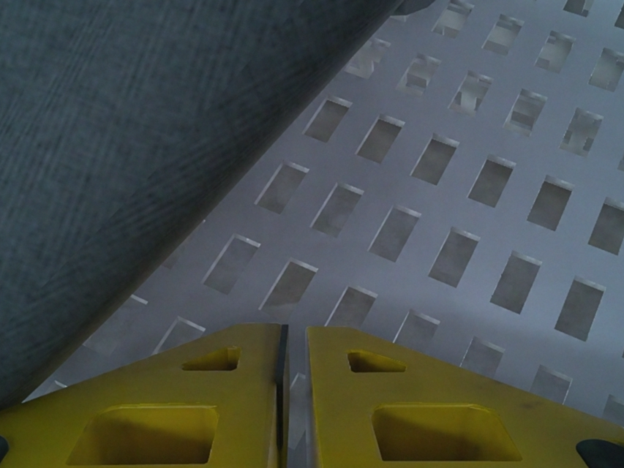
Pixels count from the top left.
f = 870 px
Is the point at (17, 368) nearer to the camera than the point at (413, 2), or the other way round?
The point at (17, 368).

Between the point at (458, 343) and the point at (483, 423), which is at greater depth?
The point at (458, 343).

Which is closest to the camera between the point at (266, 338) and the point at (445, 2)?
The point at (266, 338).

